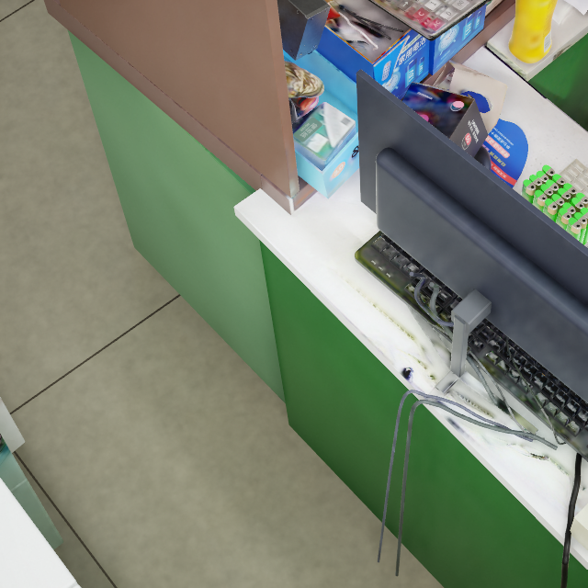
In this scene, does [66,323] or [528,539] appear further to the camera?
[66,323]

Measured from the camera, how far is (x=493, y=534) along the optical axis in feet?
7.710

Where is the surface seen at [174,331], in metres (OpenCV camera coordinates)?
(-0.235, 0.073, 3.089)

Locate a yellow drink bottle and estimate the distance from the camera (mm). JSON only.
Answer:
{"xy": [539, 16], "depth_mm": 2262}

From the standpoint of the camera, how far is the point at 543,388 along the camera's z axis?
2.086m

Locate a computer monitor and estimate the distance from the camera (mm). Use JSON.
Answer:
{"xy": [410, 182], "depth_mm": 1937}

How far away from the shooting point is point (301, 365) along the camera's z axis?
8.592ft

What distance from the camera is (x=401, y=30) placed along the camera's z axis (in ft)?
7.153

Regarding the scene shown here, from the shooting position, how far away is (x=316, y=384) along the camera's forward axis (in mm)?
2623

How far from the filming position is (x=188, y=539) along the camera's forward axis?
2892mm

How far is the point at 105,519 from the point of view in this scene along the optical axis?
2.920 metres

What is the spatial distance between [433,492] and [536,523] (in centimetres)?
34.0

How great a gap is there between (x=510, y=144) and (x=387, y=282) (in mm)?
298

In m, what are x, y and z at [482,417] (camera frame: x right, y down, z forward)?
(0.251, 0.164, 2.103)

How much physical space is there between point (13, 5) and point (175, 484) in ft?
3.923

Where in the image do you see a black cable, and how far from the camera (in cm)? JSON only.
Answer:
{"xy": [568, 532], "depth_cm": 201.6}

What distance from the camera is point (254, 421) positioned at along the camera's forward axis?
2.992 m

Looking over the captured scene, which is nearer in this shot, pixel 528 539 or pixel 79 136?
pixel 528 539

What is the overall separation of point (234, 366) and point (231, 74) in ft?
3.491

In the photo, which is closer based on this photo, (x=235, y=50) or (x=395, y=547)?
(x=235, y=50)
